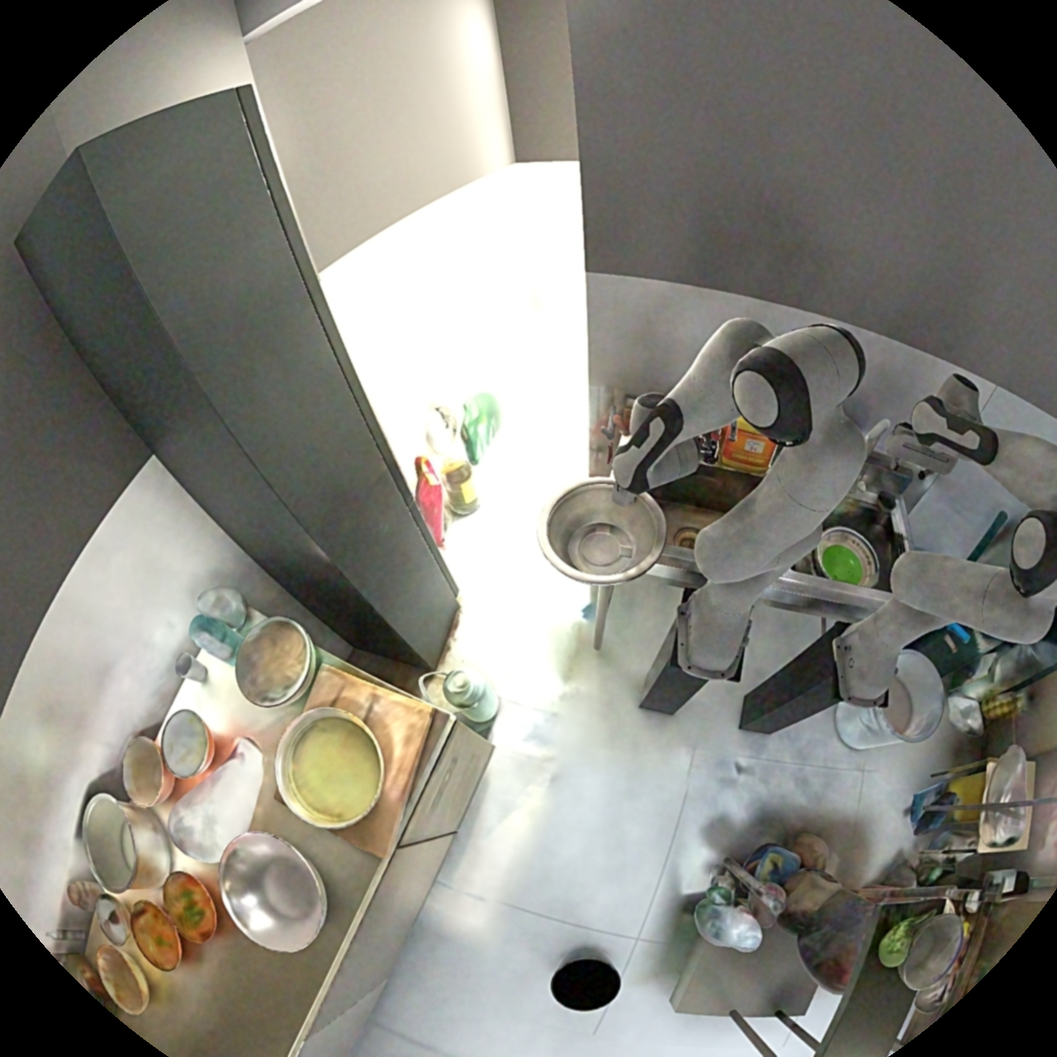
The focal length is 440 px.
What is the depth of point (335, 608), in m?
1.352
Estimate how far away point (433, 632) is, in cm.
167.1
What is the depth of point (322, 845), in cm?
74.3
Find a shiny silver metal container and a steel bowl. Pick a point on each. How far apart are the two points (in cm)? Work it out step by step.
Shiny silver metal container: pixel (256, 892), depth ≈ 64.5 cm
Steel bowl: pixel (600, 552), depth ≈ 109.0 cm
Gap in the image plane ≈ 114.8 cm
Depth gap = 109.0 - 64.5 = 44.5 cm
Total distance = √(gap in the image plane² + depth gap²) = √(114.8² + 44.5²) = 123.1 cm
